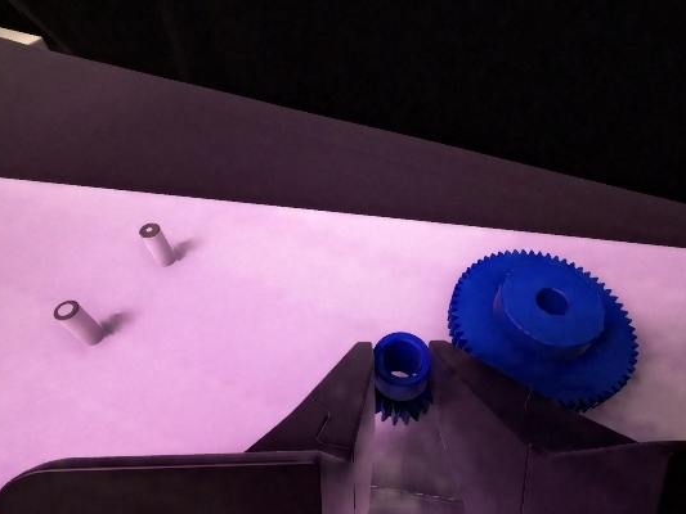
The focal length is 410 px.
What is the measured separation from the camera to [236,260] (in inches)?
6.93

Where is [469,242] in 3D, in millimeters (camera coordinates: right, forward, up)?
(55, 178, 7)

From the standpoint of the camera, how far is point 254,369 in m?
0.14

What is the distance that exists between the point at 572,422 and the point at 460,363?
0.093 ft

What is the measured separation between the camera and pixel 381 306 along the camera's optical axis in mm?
159

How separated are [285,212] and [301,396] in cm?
8.7

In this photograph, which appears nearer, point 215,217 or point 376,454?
point 376,454

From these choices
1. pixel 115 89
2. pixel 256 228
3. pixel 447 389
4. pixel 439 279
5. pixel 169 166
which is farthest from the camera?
pixel 115 89

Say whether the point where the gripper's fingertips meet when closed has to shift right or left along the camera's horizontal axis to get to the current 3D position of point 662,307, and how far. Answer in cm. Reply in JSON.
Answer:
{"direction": "right", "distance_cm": 10.8}

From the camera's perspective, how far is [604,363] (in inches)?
5.15

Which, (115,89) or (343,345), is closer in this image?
(343,345)

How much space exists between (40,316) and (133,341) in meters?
0.04

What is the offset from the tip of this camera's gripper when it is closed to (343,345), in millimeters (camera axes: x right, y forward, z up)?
(-14, 40, -4)

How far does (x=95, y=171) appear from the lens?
8.90 inches

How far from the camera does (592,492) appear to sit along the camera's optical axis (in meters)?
0.04

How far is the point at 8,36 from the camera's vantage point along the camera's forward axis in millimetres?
863

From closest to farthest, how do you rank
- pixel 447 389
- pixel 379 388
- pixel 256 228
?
pixel 447 389, pixel 379 388, pixel 256 228

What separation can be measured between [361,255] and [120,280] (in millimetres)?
99

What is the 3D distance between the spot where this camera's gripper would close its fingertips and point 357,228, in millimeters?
86

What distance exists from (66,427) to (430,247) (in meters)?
0.14

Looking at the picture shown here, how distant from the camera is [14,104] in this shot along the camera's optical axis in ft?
0.89

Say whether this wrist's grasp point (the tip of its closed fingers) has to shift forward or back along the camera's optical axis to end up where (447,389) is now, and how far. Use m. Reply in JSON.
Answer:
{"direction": "back", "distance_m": 0.021}

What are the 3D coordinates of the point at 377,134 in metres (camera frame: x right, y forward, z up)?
(0.021, 0.241, 0.072)

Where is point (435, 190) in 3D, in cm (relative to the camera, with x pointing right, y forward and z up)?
(4.8, 20.9, 3.4)

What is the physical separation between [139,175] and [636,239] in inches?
9.76

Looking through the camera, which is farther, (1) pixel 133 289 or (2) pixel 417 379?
(1) pixel 133 289

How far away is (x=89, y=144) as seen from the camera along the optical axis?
0.793 ft
